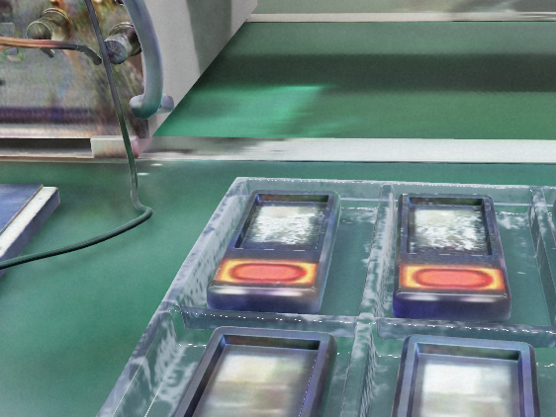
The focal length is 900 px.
The distance from the camera to the thin black cable near <88, 1> comes out to fifty-seven centimetres.
The depth of the spot at <7, 186> is fifty-seven centimetres.
The distance separating the spot at <7, 186> and the thin black cable near <88, 1> is roughly thirteen centimetres.
